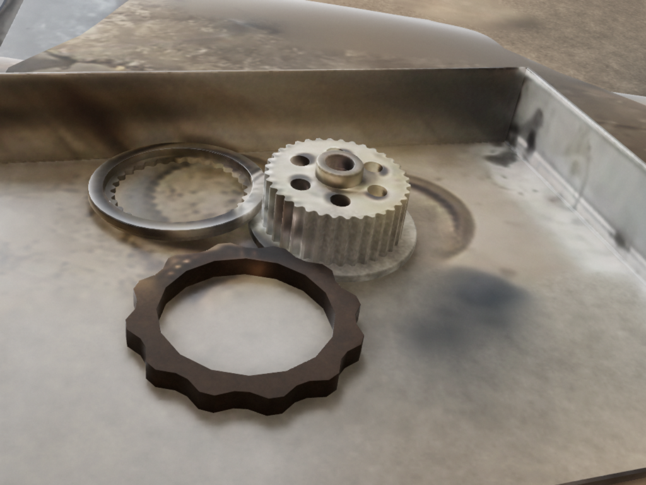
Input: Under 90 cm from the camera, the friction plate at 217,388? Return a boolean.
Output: True
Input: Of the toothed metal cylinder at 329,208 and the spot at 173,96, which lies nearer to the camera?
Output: The toothed metal cylinder at 329,208
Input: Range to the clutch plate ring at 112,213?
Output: ~46.9 cm
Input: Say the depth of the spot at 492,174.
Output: ~58.2 cm
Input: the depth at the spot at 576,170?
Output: ~54.8 cm
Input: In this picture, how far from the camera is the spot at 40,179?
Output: ~50.8 cm
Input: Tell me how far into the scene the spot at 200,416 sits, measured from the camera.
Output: ~36.3 cm
